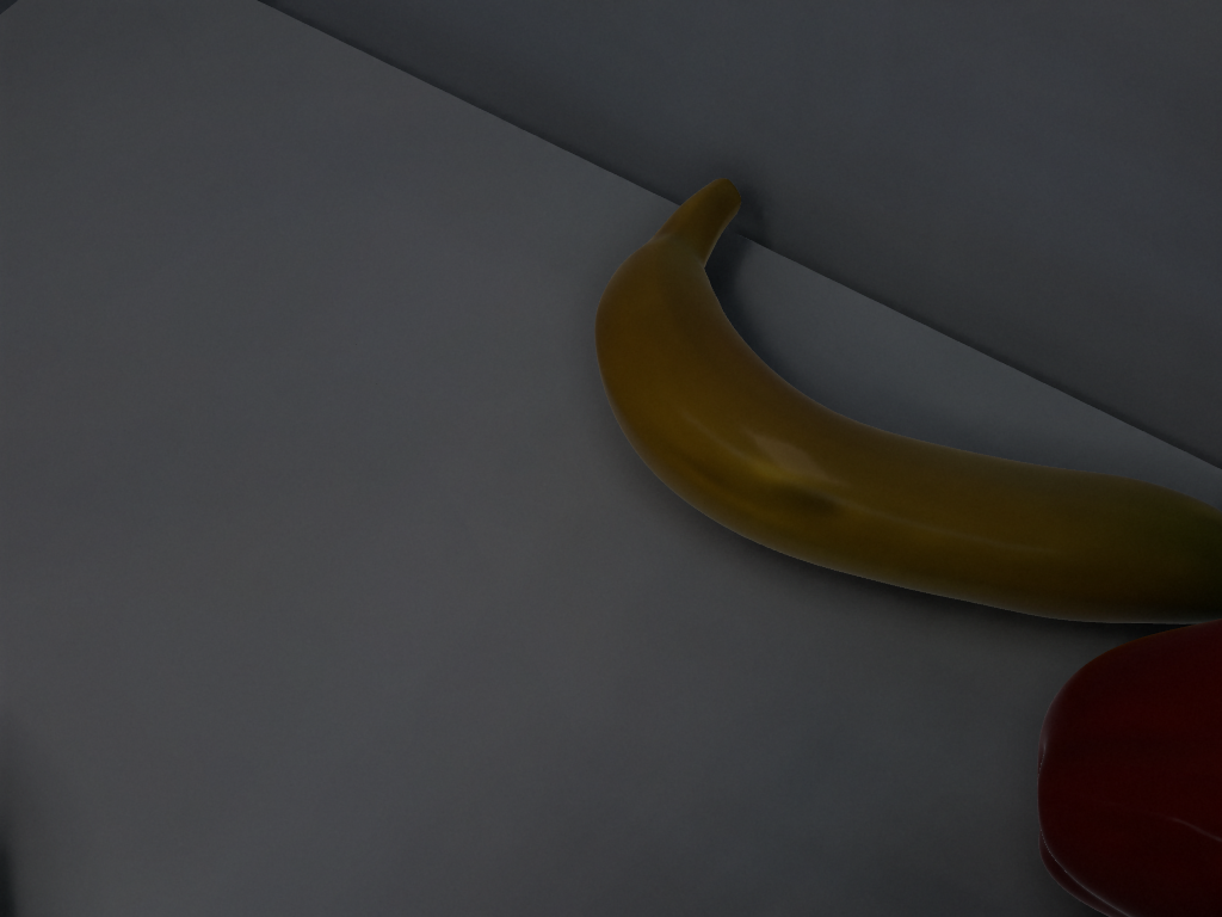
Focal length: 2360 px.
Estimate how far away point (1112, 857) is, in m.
0.473
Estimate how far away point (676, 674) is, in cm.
55.8
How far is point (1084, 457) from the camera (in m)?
0.589
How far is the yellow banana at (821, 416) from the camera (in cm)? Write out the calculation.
Physical size ≈ 15.1 cm
Edge pixels: (612, 276), (1127, 623)
Size in pixels = √((1127 − 612)² + (623 − 276)²) = 621 px
Depth = focal length × physical size ÷ size in pixels = 2360 × 15.1 ÷ 621 = 57.4 cm
